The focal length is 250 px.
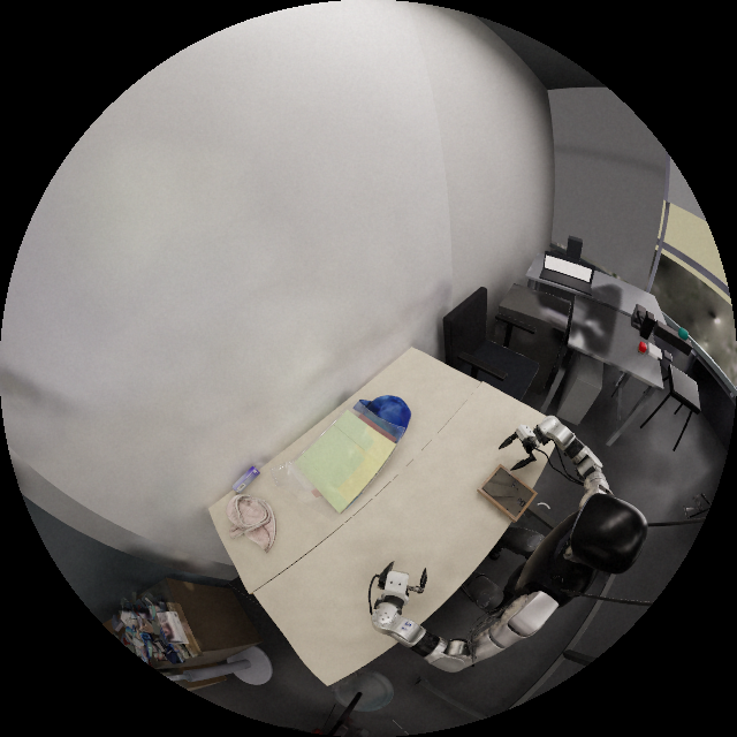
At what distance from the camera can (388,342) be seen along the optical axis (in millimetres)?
1140

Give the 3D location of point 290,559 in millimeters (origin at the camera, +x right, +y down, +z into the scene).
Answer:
(-251, 615, 633)

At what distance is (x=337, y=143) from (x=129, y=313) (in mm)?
749

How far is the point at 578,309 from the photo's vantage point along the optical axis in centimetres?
129.3

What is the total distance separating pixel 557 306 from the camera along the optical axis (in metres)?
1.457

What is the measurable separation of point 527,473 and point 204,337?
3.551ft

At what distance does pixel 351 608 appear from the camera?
0.499 metres

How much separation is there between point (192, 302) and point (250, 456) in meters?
0.609

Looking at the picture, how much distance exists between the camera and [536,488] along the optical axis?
1250mm

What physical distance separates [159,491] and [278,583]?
522mm

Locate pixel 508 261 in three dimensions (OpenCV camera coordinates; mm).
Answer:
(1168, -889, 1774)

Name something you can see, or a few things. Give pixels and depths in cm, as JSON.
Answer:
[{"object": "pale green packet", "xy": [356, 437], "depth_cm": 88.1}, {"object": "office chair", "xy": [464, 332], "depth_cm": 140.2}]

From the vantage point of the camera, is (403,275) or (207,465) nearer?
(207,465)

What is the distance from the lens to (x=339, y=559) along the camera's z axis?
2.045ft

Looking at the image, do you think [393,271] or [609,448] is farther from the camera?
[609,448]

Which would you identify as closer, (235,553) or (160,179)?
(160,179)

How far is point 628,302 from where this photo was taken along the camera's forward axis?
4.104 ft

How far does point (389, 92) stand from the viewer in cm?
52.6
